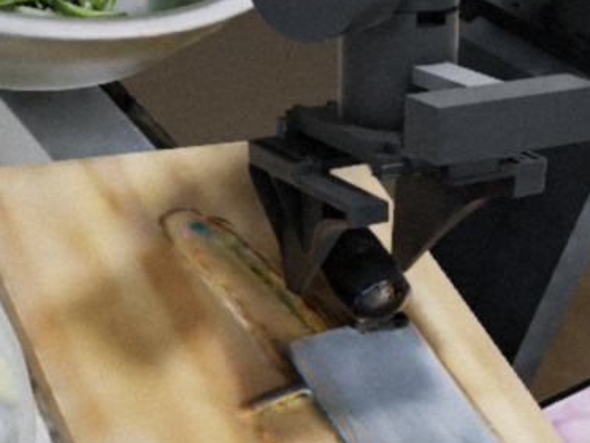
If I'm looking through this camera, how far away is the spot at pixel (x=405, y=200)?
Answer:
764 mm.
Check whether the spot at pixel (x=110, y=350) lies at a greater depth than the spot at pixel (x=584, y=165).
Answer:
No.
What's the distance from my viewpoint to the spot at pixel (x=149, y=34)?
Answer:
755 mm.
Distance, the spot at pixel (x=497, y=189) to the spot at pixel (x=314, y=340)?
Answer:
122 mm.
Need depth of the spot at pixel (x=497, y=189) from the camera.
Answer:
694 mm.
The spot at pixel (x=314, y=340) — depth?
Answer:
724 mm.
